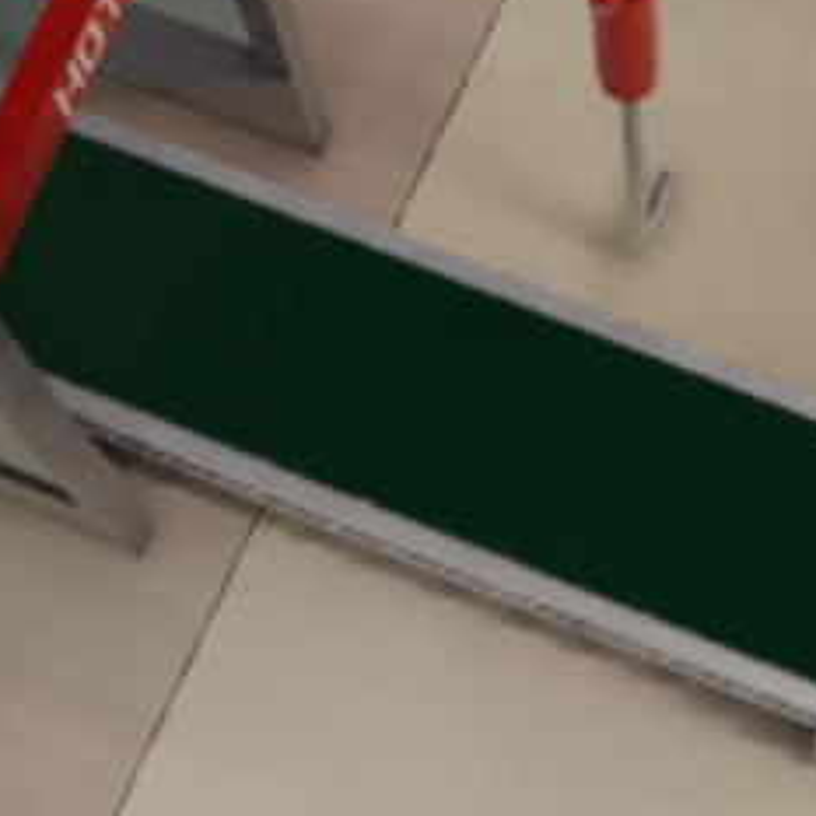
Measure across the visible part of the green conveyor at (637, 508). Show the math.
Physical size ≈ 10.1 cm
Edge pixels: (588, 636), (699, 347)
Size in the image = √((699 - 588)² + (636 - 347)²) = 310 px
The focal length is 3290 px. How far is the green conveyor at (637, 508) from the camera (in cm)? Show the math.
Depth = focal length · physical size / size in the image = 3290 · 10.1 / 310 = 107.2 cm
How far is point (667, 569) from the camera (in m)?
1.055
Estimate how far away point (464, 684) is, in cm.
112.2
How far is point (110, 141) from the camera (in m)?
1.109
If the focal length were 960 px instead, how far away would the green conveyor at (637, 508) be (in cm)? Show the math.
Depth = focal length · physical size / size in the image = 960 · 10.1 / 310 = 31.3 cm
